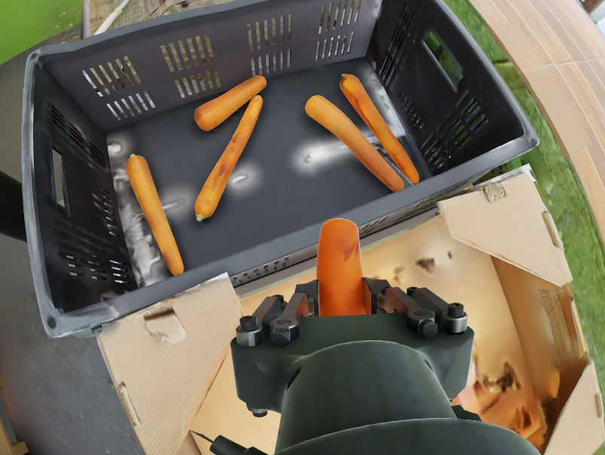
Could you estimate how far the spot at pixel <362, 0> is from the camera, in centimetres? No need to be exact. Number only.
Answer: 48
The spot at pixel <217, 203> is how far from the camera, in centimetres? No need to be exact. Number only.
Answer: 52
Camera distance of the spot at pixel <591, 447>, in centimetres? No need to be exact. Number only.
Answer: 27
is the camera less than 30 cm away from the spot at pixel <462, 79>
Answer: no
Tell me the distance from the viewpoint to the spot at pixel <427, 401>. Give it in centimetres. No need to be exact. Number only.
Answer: 6
